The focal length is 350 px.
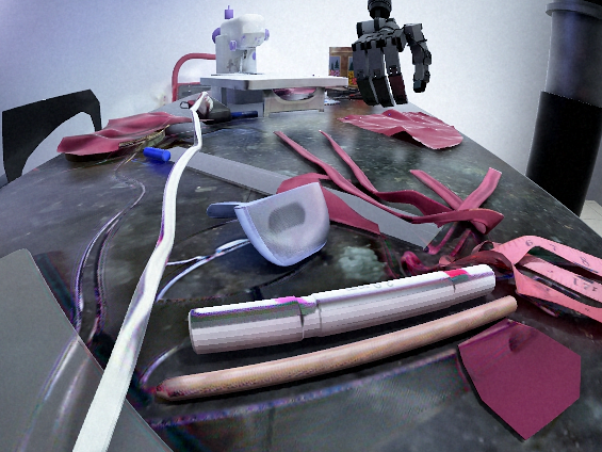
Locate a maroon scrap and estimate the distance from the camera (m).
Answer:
(522, 381), 0.109 m

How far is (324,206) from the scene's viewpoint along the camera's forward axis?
0.204 metres

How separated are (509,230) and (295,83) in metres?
0.440

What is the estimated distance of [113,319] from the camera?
0.478 feet

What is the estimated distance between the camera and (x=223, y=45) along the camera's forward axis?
0.741 metres

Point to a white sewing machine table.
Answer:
(281,79)

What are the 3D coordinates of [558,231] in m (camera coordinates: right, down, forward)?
(0.202, 0.004, 0.223)

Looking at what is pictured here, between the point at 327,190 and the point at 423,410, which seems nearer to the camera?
the point at 423,410

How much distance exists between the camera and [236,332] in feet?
0.407

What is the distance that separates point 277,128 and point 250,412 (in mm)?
442

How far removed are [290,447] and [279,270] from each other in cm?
10.0

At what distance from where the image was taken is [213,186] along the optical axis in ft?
0.962

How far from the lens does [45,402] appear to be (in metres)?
0.091

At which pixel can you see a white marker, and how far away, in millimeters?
(332,307), 133 millimeters

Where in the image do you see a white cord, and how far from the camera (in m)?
(123, 359), 0.080 m

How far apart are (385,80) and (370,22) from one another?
342 mm

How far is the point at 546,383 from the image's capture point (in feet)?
0.348

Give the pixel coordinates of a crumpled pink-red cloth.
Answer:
[130,131]

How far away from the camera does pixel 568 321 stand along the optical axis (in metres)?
0.138

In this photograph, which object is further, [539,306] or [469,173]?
[469,173]

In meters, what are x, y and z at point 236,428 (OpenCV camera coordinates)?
(-0.022, 0.067, 0.102)

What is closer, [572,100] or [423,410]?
[423,410]
